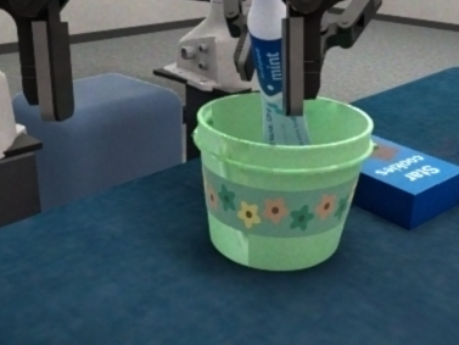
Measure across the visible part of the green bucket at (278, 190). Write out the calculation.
Real size ≈ 12.4 cm
Edge pixels: (203, 177), (355, 187)
Size in pixels = √((355 - 203)² + (187 - 177)²) = 152 px
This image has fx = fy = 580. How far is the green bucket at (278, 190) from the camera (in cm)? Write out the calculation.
Depth = focal length · real size / size in pixels = 580 · 12.4 / 152 = 47.3 cm
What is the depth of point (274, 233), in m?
0.453
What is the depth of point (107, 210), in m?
0.559
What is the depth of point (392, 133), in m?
0.804
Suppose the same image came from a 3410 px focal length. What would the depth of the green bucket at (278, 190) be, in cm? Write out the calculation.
Depth = focal length · real size / size in pixels = 3410 · 12.4 / 152 = 278.2 cm
